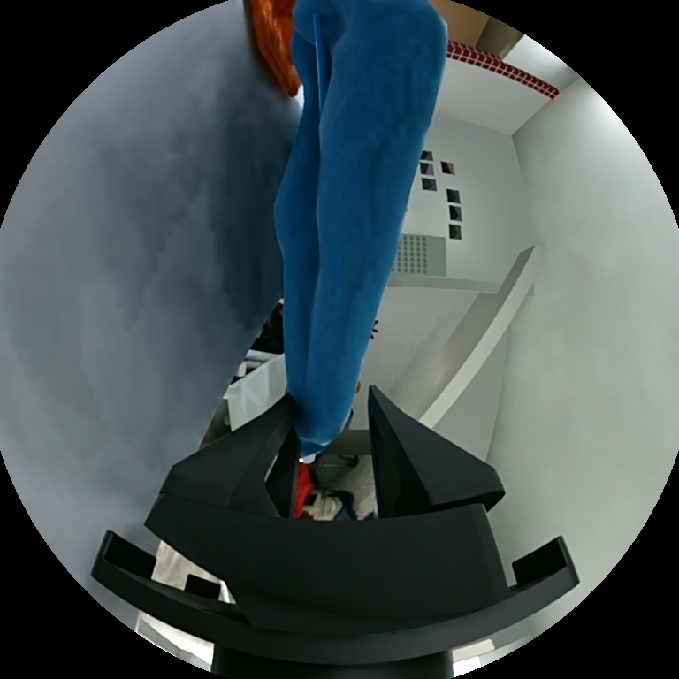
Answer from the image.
Checking: how far is the blue cloth at (315, 204) from the spot at pixel (196, 385), in inches?
About 4.0 inches
What is the direct line distance between the spot at pixel (223, 291) and the spot at pixel (330, 294), in inches?
About 4.0 inches
What is the depth value of the blue cloth at (315, 204), in inches?
About 3.7 inches
Find which of the spot at pixel (295, 576) and the spot at pixel (257, 396) lies farther from the camera.
The spot at pixel (257, 396)
Camera distance of the spot at pixel (330, 294), in inches?
About 2.5 inches
